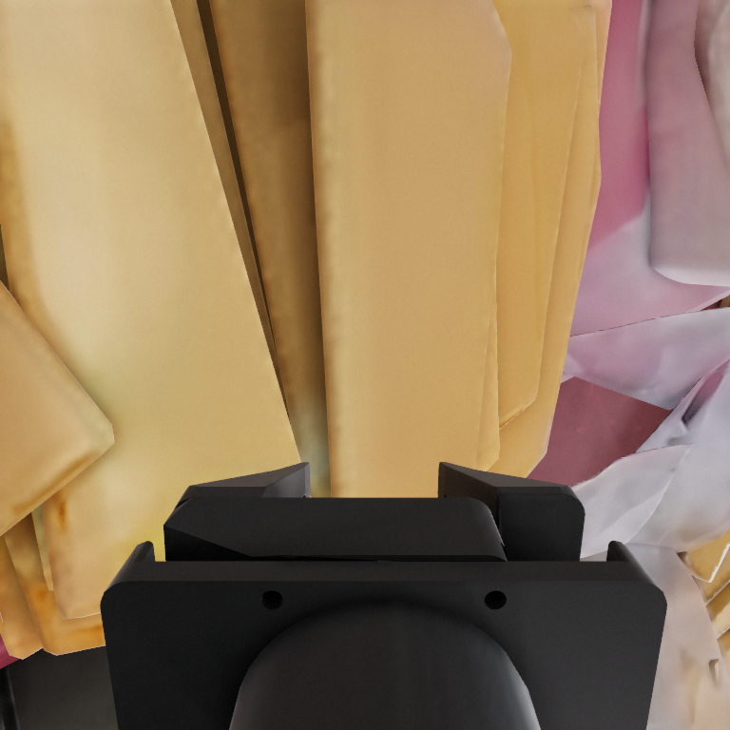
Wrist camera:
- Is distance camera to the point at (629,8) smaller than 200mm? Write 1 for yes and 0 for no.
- 0
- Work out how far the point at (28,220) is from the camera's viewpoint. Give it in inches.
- 9in
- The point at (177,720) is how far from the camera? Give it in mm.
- 111mm
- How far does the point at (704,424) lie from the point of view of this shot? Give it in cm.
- 57cm
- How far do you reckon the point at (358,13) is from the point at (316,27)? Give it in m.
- 0.02m
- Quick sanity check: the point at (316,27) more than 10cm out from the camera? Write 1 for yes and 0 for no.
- 1
